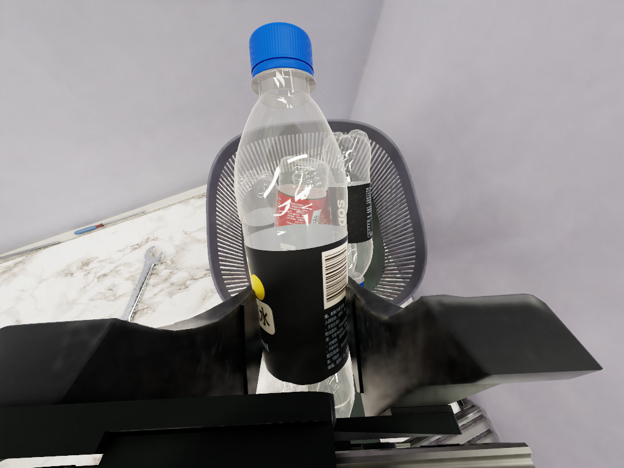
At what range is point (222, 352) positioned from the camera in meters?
0.078

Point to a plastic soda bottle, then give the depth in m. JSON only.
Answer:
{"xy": [298, 353], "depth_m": 0.109}

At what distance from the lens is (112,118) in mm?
330

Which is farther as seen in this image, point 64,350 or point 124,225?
point 124,225

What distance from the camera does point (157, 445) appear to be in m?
0.026

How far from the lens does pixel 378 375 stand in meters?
0.073

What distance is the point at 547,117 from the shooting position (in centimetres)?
19.2

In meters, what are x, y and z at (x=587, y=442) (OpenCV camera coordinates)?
(0.359, 0.272, 0.271)

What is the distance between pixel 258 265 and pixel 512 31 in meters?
0.309

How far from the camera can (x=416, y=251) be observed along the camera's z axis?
25.0 centimetres

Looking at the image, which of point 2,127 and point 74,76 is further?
point 2,127

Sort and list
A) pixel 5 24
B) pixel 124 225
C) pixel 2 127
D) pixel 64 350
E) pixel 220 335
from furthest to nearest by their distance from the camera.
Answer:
pixel 124 225, pixel 2 127, pixel 5 24, pixel 220 335, pixel 64 350

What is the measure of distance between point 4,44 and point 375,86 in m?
0.493

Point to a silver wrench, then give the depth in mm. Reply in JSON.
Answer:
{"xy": [133, 303], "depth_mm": 482}

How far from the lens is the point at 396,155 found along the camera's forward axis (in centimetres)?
26.8

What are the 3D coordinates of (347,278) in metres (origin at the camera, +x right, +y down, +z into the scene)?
(0.021, 0.026, 0.121)

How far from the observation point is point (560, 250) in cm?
22.0

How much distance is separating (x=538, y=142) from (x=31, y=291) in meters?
0.952

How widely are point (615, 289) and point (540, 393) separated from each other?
0.737 ft

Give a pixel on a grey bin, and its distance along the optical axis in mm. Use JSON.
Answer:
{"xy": [344, 127], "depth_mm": 279}
